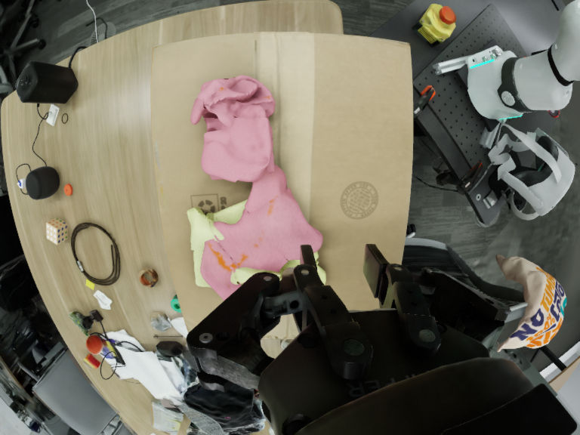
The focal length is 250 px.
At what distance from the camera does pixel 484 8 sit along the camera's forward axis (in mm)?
397

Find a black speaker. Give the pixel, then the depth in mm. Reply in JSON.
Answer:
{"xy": [53, 81], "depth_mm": 372}

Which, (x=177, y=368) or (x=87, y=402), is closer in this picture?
(x=177, y=368)

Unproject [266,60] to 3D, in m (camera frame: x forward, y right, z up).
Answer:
(0.273, -0.029, 0.194)

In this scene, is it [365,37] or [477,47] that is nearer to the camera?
[365,37]

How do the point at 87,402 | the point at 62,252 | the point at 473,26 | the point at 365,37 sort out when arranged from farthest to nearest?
the point at 87,402 > the point at 62,252 > the point at 473,26 > the point at 365,37

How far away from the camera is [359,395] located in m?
0.055

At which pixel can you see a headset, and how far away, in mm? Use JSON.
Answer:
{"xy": [559, 172], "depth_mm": 317}

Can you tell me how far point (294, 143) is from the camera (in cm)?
30.8

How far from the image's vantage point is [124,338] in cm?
71.2

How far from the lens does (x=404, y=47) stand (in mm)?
268

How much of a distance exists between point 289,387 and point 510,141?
2.439ft

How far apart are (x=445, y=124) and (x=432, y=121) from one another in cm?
3.5

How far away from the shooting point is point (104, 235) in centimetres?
60.1

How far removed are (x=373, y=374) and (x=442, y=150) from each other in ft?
1.997

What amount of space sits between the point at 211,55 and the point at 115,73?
0.440m

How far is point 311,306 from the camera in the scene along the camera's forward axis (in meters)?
0.088

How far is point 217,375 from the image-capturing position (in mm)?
82

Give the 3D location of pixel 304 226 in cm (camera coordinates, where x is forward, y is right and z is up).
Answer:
(30.8, 1.8, -1.1)

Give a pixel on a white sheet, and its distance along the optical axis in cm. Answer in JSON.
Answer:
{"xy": [147, 377], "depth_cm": 72.1}
